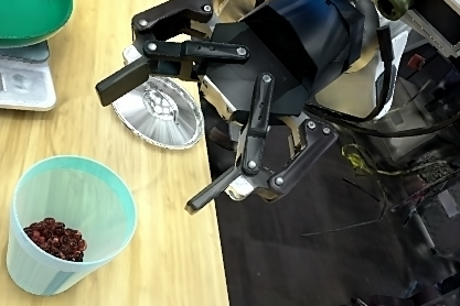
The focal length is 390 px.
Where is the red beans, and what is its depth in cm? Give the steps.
Location: (46, 230)
Edges: (44, 219), (61, 242)
Size in pixels = √((61 − 44)² + (242 − 219)²) = 29 px
True size ≈ 2.2 cm
Depth = focal length × true size / size in pixels = 390 × 2.2 / 29 = 29.6 cm
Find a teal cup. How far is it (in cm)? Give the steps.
Location: (74, 203)
Edges: (68, 288), (77, 156)
Size in pixels = √((77 − 68)² + (288 − 156)²) = 132 px
True size ≈ 8.8 cm
Depth = focal length × true size / size in pixels = 390 × 8.8 / 132 = 26.0 cm
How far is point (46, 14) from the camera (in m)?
0.401
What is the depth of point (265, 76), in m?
0.245
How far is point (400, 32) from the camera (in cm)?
27.3
